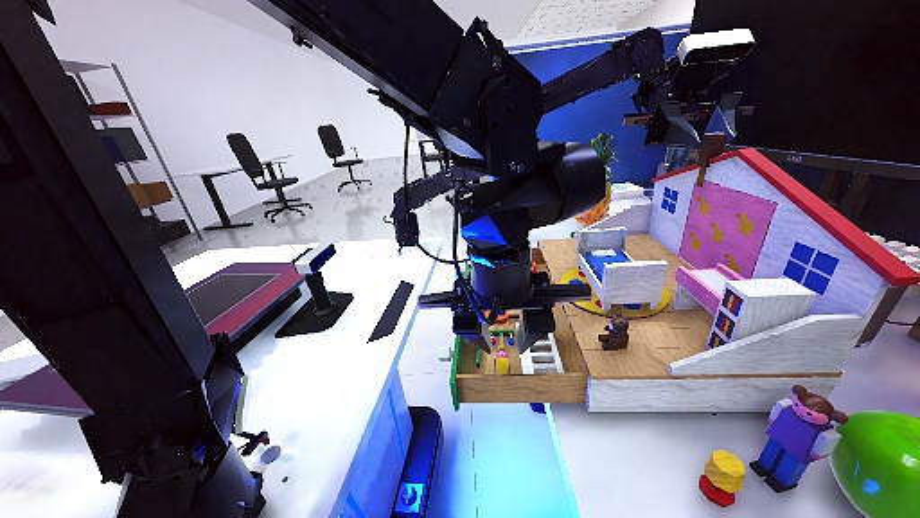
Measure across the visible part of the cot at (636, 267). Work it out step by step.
Physical span ≈ 10.1 cm
Edge pixels: (582, 270), (668, 266)
Span in pixels = sqrt((668 - 582)^2 + (270 - 266)^2) = 86 px
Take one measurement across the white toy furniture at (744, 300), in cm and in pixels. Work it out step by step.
Physical span ≈ 4.9 cm
Edge pixels: (743, 280), (747, 336)
Span in pixels = sqrt((747 - 743)^2 + (336 - 280)^2) = 56 px
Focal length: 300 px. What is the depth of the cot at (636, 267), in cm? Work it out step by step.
Distance = focal length * physical span / span in pixels = 300 * 10.1 / 86 = 35.2 cm
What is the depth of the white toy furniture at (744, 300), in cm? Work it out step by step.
Distance = focal length * physical span / span in pixels = 300 * 4.9 / 56 = 26.2 cm
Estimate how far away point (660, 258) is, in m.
0.478
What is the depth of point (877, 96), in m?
0.383
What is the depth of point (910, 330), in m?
0.355
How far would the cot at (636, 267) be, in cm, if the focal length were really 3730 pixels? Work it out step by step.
Distance = focal length * physical span / span in pixels = 3730 * 10.1 / 86 = 438.1 cm
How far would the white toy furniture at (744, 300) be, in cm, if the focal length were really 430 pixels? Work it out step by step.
Distance = focal length * physical span / span in pixels = 430 * 4.9 / 56 = 37.6 cm
